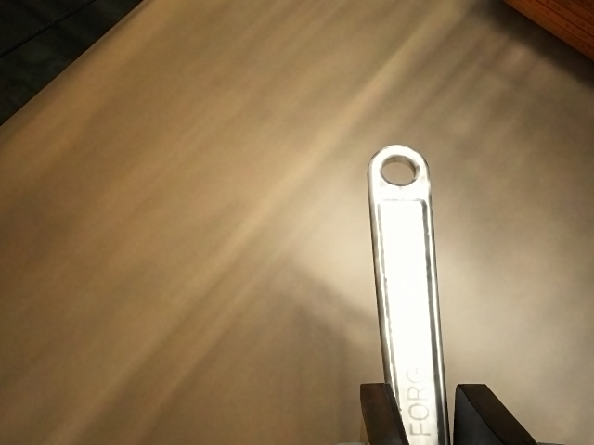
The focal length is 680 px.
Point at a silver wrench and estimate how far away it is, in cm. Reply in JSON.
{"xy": [416, 317], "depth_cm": 17.5}
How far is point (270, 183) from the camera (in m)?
0.27
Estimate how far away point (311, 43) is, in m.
0.30
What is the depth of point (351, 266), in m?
0.25
